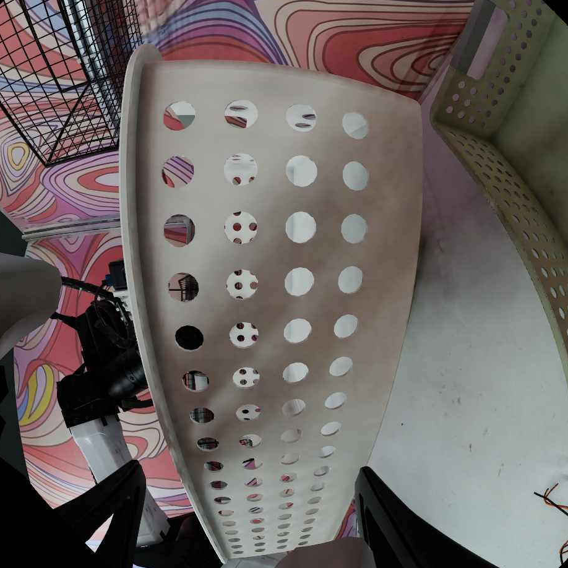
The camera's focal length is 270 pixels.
The nearer to the camera, of pixel (562, 232) and the white basket at (309, 213), is the white basket at (309, 213).
The estimated depth of pixel (415, 385) from the camera is 0.372 m.
The distance from the camera to the black wire basket at (25, 139) comes out to 0.137 m.
The z-distance from the camera to pixel (231, 484) is 0.093 m.
Going straight from the green basket at (520, 127) to the black wire basket at (25, 139) covers 0.454 m.
The depth of the green basket at (520, 127) is 0.164 m.
The estimated depth of pixel (143, 544) from the camera is 0.194 m.
Seen from the camera, of pixel (324, 358) and pixel (409, 464) the further one is pixel (409, 464).
